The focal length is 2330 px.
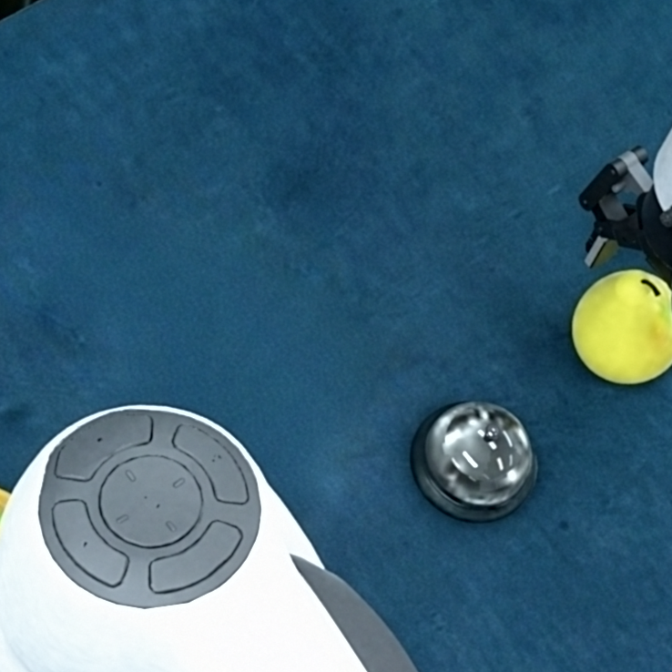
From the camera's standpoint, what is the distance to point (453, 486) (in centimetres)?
143.2

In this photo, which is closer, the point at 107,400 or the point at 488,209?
the point at 107,400

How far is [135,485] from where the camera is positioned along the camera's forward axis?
72.1 centimetres

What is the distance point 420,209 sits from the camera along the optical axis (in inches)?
60.54

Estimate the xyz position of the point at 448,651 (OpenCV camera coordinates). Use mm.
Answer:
(68, 191, 1410)

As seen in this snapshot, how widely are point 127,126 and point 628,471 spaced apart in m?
0.39

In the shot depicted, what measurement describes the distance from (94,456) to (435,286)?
80.6 cm

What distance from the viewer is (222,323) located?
4.840 feet

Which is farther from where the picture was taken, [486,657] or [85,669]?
[486,657]

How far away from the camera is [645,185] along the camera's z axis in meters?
1.39

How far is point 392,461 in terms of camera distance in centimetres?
145.6

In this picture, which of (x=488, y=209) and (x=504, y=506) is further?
(x=488, y=209)

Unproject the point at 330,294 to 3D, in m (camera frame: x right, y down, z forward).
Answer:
(-0.004, -0.027, 1.498)

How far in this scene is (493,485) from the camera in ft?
4.69

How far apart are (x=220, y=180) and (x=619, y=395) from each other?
0.965 feet

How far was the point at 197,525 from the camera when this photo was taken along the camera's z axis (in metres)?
0.71

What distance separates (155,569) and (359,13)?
93.8cm
